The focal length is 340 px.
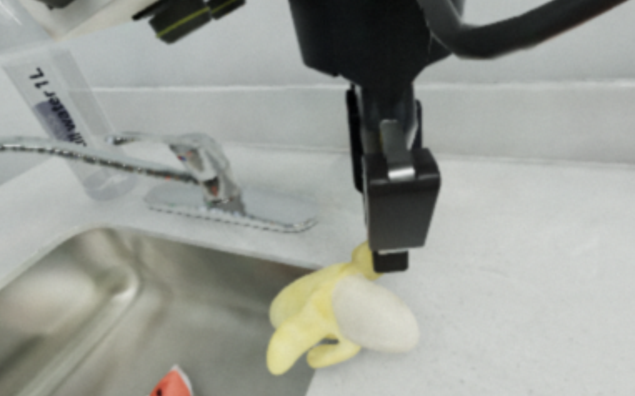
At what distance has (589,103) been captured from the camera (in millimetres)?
355

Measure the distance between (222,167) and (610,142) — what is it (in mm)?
428

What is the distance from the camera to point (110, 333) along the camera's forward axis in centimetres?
49.1

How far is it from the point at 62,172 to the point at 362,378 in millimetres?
608

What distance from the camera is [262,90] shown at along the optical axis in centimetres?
49.5

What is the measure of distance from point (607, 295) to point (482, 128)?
22.0 cm

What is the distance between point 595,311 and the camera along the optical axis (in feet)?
0.828

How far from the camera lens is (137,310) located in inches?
20.30

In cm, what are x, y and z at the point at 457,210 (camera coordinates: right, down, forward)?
(15.0, 1.2, 36.3)

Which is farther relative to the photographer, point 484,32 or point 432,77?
point 432,77

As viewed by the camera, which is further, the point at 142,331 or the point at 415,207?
the point at 142,331

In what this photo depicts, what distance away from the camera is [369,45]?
0.409 feet

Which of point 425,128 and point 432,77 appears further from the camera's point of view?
point 425,128

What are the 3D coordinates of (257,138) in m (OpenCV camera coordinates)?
(-0.095, -0.097, 0.555)

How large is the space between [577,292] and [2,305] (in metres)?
0.580

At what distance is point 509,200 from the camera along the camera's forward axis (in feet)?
1.191

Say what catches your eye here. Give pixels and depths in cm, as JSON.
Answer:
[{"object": "faucet", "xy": [199, 203], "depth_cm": 41.8}, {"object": "tap lever", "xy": [197, 148], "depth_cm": 35.0}, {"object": "banana", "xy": [370, 316], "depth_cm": 21.4}]

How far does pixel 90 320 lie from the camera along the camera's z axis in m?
0.495
